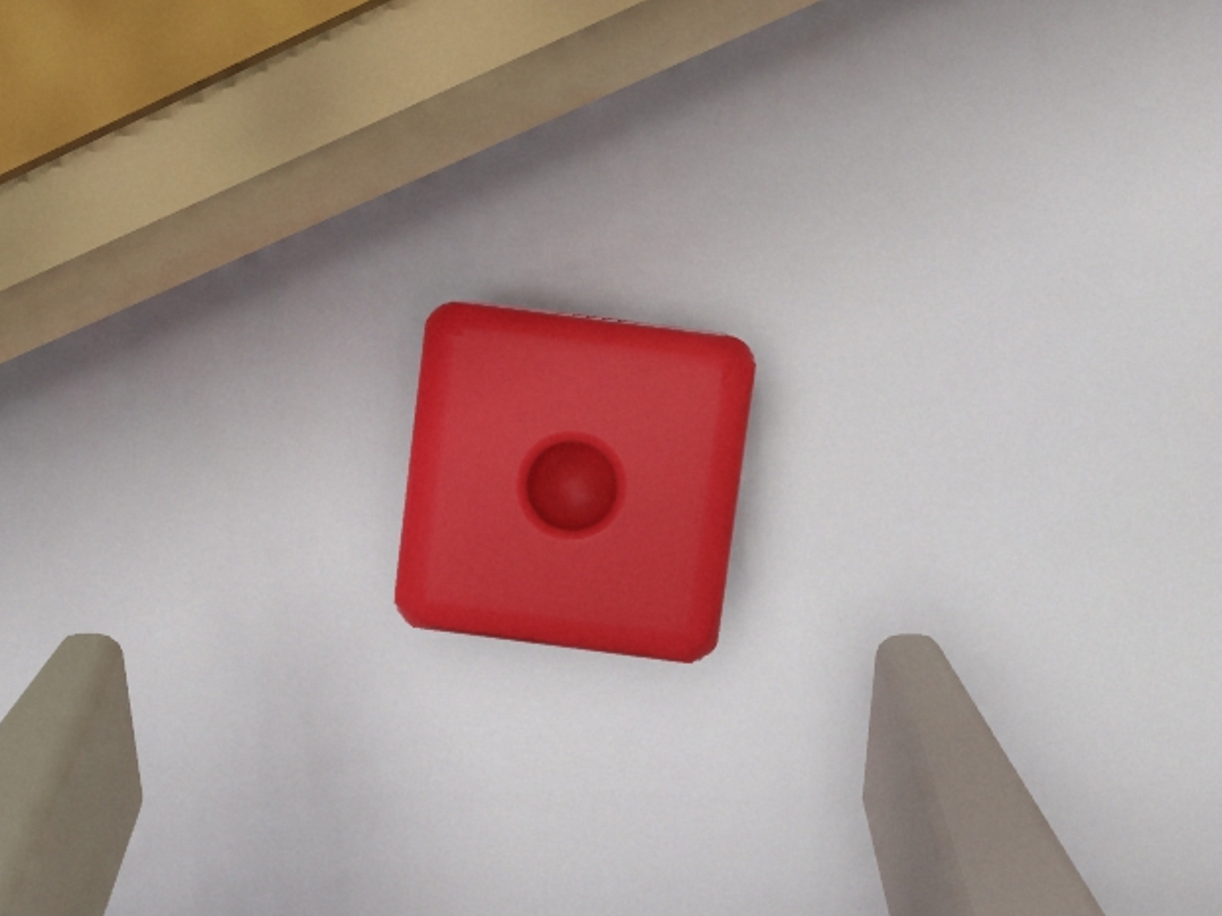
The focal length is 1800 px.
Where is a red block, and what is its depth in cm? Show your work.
Position in the image: (605, 498)
Endpoints: (408, 460), (738, 502)
Apparent span = √((738 − 408)² + (502 − 460)²) = 333 px
True span ≈ 3.3 cm
Distance from the camera = focal length × true span / apparent span = 1800 × 3.3 / 333 = 17.8 cm
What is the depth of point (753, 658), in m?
0.214
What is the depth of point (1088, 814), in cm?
21.5
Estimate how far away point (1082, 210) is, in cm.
20.6
